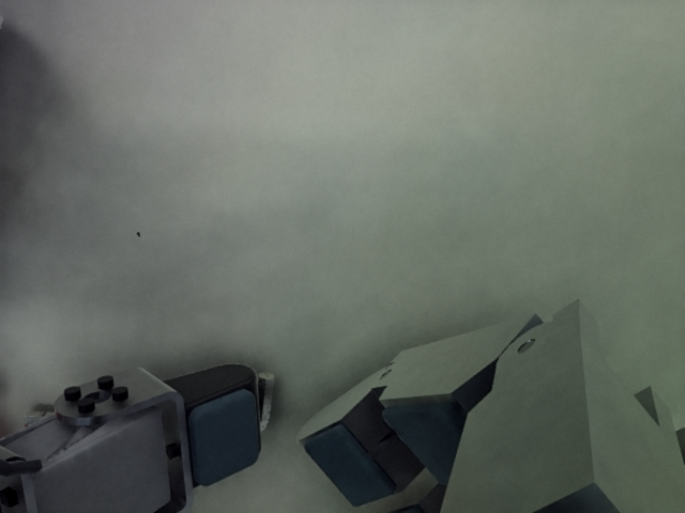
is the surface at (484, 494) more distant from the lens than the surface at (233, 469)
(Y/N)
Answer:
N.
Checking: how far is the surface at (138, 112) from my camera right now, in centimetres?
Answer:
~17.9cm.
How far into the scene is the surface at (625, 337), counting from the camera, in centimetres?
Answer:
~20.2cm.
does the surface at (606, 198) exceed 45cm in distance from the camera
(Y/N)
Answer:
N.
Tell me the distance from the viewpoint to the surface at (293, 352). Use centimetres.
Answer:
~19.9cm.
